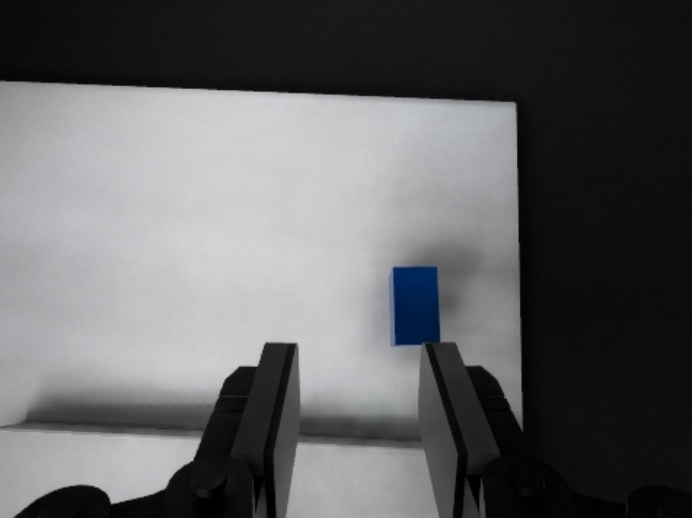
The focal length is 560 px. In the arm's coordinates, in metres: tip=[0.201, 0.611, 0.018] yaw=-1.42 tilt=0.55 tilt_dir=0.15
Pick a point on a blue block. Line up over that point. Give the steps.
Blue block: at (413, 288)
Spot straight below the gripper: (356, 385)
Offset right in the image ≈ 0.015 m
Offset up in the image ≈ 0.026 m
Image right, in the arm's axes = (cos(yaw), sin(yaw)) = (cos(-1.42), sin(-1.42)) = (0.150, -0.989)
Image up, in the arm's axes = (-sin(yaw), cos(yaw)) = (0.989, 0.150)
Move = offset right × image right + offset up × image up = 0.015 × (0.150, -0.989) + 0.026 × (0.989, 0.150) = (0.028, -0.011) m
New position = tip + move = (0.201, 0.611) + (0.028, -0.011) = (0.229, 0.600) m
Length of the move = √(0.028² + (-0.011)²) = 0.030 m
Lined up to begin with (within 0.02 m)? 0.030 ≥ 0.02, so no
